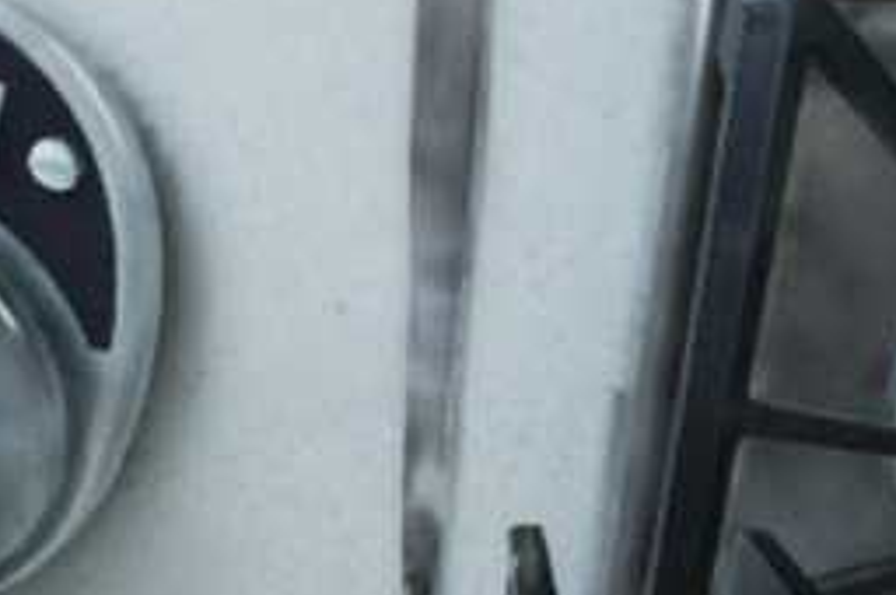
Query: whats the distance to the long metal utensil @ x=442, y=250 from the gripper fingers
In inches, please.
Result: about 5 inches
Query: Which gripper-frame move puts the fingers right at the spot at pixel x=320, y=572, in inches?
Result: left: 3 inches, down: 2 inches and forward: 5 inches
